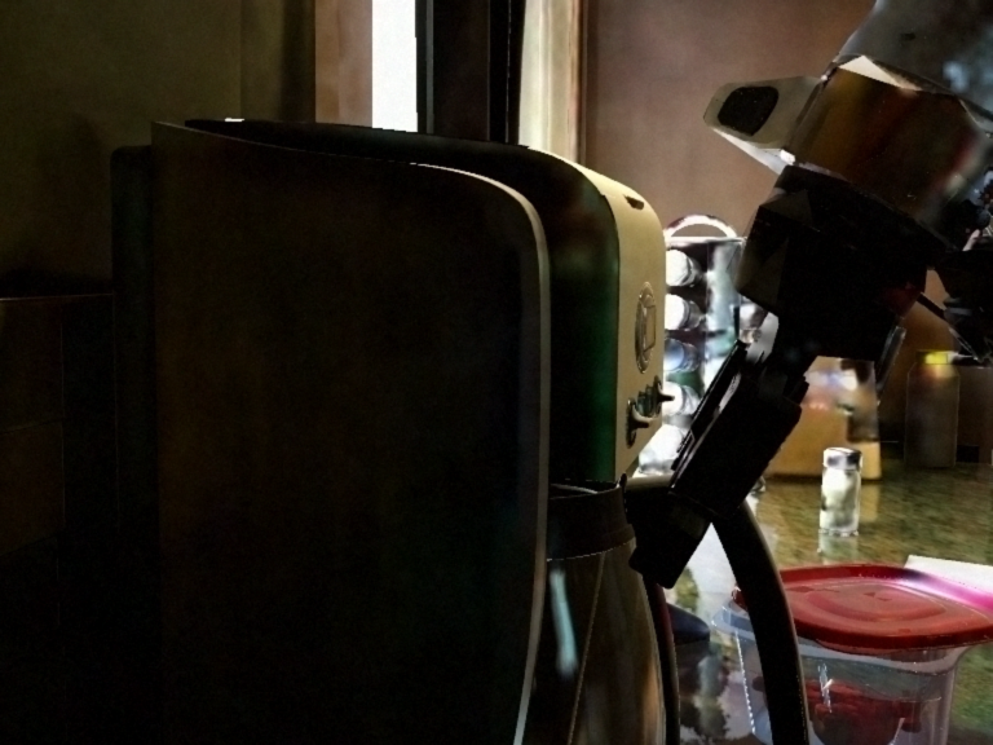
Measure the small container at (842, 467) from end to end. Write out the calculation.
Physical span ≈ 9.7 cm
Edge pixels: (838, 532), (843, 447)
Span in the image = sqrt((843 - 838)^2 + (532 - 447)^2) = 85 px
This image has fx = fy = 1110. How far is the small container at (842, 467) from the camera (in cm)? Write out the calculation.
Distance = focal length * physical span / span in the image = 1110 * 9.7 / 85 = 126.7 cm
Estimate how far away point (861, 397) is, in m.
1.570
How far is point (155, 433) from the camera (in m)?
0.452
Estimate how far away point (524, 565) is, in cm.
41.4
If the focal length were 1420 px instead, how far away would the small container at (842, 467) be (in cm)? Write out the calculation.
Distance = focal length * physical span / span in the image = 1420 * 9.7 / 85 = 162.0 cm
